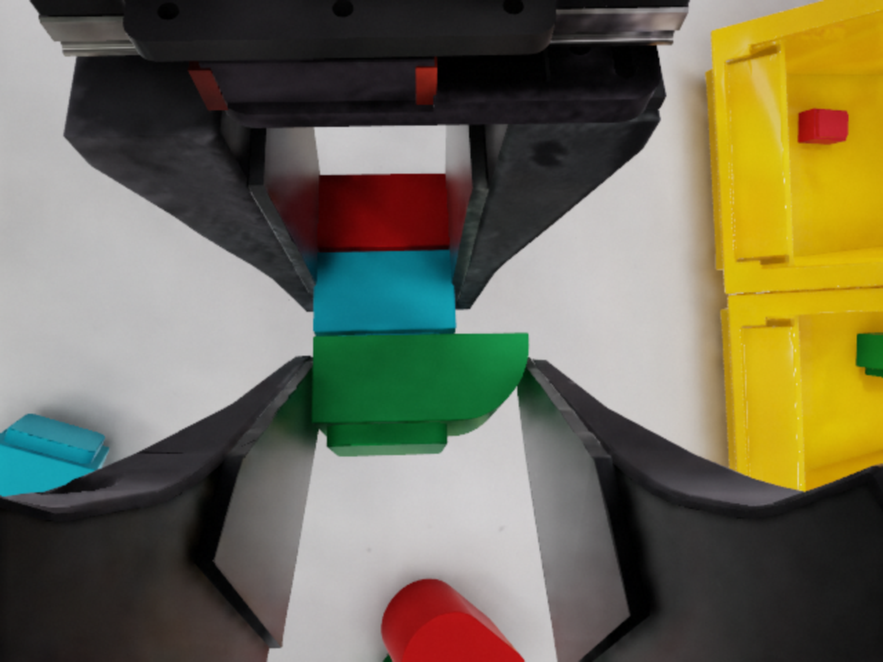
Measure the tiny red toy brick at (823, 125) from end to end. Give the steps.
Actual span ≈ 2.6 cm
Edges: (797, 124), (848, 127)
Span in the image = √((848 − 797)² + (127 − 124)²) = 51 px
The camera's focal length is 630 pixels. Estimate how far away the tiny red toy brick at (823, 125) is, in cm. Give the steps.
Distance = focal length × actual span / span in the image = 630 × 2.6 / 51 = 32.1 cm
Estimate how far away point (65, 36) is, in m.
0.079
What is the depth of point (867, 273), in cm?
26.8
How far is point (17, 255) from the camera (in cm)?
22.2
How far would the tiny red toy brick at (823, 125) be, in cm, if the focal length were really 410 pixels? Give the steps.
Distance = focal length × actual span / span in the image = 410 × 2.6 / 51 = 20.9 cm
